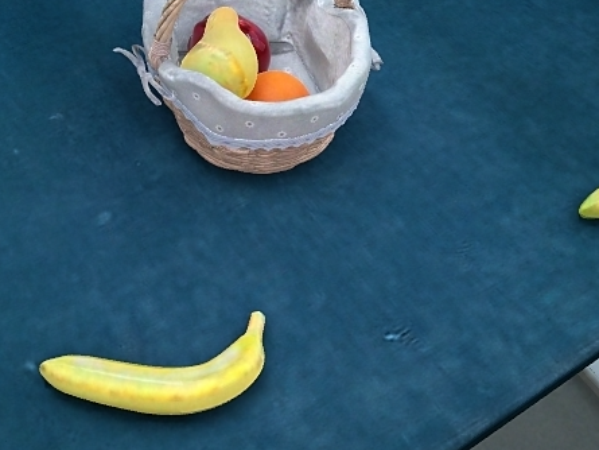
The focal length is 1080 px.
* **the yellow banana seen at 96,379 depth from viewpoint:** 0.87 meters
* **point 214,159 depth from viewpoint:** 1.04 meters
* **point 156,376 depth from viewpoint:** 0.88 meters
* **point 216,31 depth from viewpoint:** 0.98 meters
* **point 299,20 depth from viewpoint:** 1.09 meters
